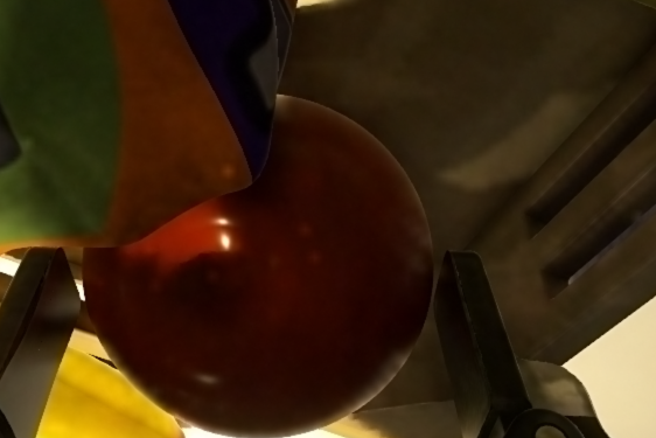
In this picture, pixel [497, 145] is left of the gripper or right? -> Right!
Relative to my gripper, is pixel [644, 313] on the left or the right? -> Confirmed: right.
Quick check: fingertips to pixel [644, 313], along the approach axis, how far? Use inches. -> 0.8in from the fingertips.
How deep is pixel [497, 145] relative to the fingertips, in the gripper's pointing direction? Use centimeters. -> 2.4cm ahead.
